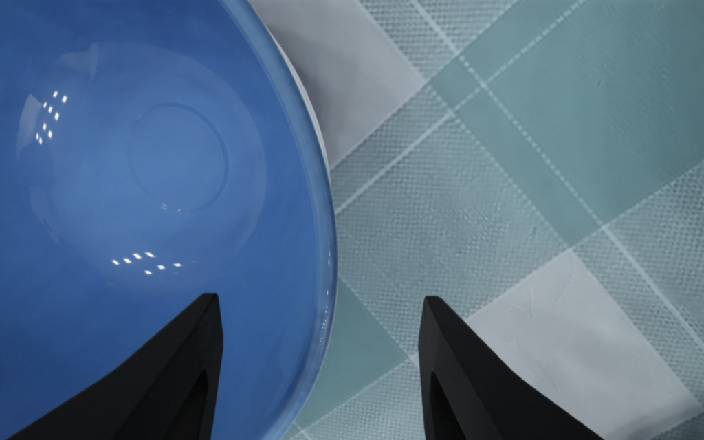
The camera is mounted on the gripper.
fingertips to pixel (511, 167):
10.3 cm
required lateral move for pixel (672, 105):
Right
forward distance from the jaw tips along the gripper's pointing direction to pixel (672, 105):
7.6 cm
